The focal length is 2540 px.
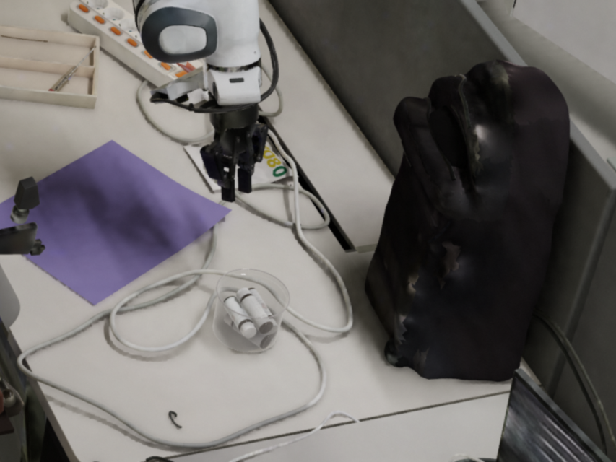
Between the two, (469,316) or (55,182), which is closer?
(469,316)

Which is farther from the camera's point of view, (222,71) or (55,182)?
(55,182)

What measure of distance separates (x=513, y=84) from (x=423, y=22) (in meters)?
0.417

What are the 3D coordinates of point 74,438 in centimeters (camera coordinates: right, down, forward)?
(-33.2, 29.5, 360.6)

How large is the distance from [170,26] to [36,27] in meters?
0.729

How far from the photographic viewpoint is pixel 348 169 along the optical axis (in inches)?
165.81

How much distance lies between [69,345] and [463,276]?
59.2 cm

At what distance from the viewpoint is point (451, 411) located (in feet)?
12.444

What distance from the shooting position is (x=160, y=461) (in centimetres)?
360.1

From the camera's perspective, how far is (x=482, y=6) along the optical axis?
4670mm

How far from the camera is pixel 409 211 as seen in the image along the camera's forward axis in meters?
3.840

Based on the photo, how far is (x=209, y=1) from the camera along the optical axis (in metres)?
3.703

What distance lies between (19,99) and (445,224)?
868mm

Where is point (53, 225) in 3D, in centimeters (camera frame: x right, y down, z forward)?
(-39.6, -0.8, 395.9)

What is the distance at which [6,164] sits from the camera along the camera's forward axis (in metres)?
4.061

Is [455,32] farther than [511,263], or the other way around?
[455,32]

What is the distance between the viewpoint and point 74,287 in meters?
3.853

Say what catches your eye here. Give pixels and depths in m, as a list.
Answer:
- power strip cord (144, 110): 4.225 m
- clear cup (240, 330): 3.779 m
- white cables (322, 256): 3.995 m
- black backpack (489, 199): 3.650 m
- small bottle (248, 300): 3.807 m
